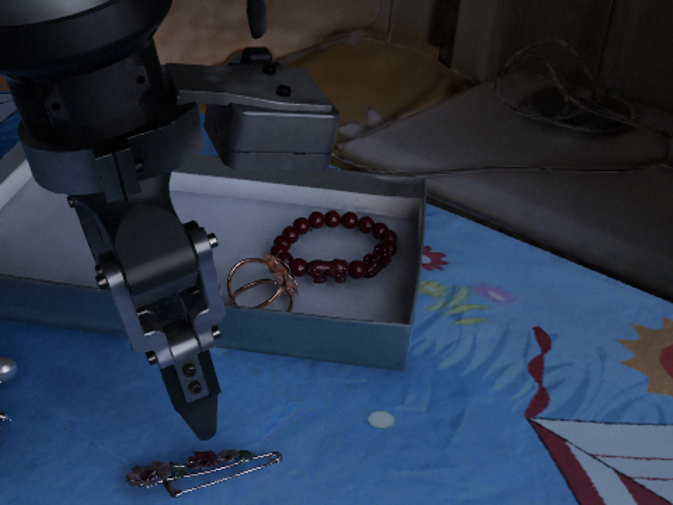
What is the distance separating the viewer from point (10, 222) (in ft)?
1.939

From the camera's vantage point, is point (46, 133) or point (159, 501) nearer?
point (46, 133)

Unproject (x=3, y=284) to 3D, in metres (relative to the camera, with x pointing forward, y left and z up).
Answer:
(0.485, 0.190, -0.018)

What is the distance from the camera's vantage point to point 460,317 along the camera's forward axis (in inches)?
20.97

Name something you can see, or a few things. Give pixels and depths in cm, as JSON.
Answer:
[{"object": "dark red bead bracelet", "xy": [387, 250], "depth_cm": 56.2}, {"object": "rose gold flower ring", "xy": [283, 278], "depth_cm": 50.7}, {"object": "flower brooch", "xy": [159, 470], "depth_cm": 40.5}]

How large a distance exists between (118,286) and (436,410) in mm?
229

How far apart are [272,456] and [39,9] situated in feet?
0.838

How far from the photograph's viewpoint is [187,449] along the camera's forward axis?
16.75 inches

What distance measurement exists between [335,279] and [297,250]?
0.048 meters

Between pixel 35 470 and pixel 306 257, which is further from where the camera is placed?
pixel 306 257

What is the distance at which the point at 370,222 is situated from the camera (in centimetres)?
59.8

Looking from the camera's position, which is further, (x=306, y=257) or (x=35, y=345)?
(x=306, y=257)

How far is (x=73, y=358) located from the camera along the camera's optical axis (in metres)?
0.478

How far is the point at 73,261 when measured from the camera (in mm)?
555

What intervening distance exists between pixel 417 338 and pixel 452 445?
8.8 cm

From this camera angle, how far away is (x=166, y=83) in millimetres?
303

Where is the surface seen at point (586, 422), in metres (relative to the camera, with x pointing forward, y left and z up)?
(0.460, -0.133, -0.091)

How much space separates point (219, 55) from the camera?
3.998ft
